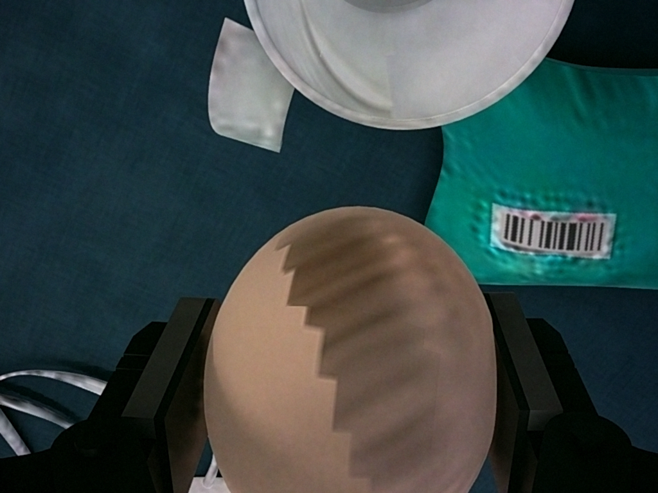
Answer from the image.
Operator: How far away from the viewer does the spot at pixel (403, 355) sit (inches)? Roughly is fine.
Robot: ~5 inches
Operator: By what amount is the spot at pixel (136, 150) deeper than the beige egg seen at (325, 406) (inches)? Roughly is fine.
Robot: ~8 inches
Operator: Give the range difference of the spot at pixel (516, 146) relative to the spot at pixel (182, 380). (in inches) Roughly is fine.
Robot: ~6 inches
Operator: For the spot at pixel (368, 364) and the spot at pixel (636, 303), whose distance to the camera is larger?
Robot: The spot at pixel (636, 303)
